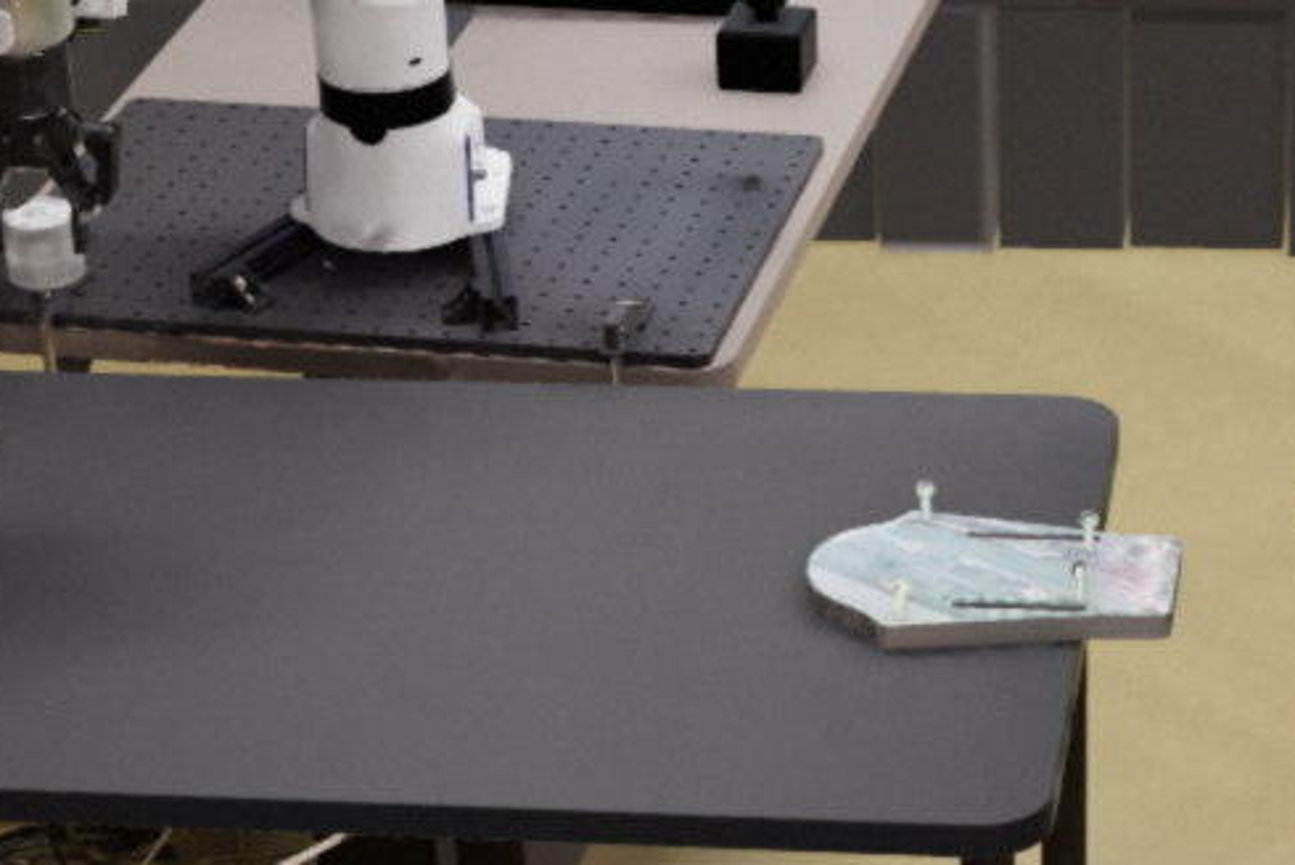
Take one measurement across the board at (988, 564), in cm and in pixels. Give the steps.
Real size ≈ 27.7 cm
Opposite edges: (809, 564), (1180, 564)
Size in the image = 1180 - 809 = 371 px
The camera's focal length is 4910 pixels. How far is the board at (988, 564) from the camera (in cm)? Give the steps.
Distance = focal length · real size / size in the image = 4910 · 27.7 / 371 = 366.6 cm
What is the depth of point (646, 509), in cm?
382.8
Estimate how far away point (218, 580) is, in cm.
376.1
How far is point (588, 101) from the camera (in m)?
4.523
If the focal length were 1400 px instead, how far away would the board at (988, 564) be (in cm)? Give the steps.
Distance = focal length · real size / size in the image = 1400 · 27.7 / 371 = 104.5 cm
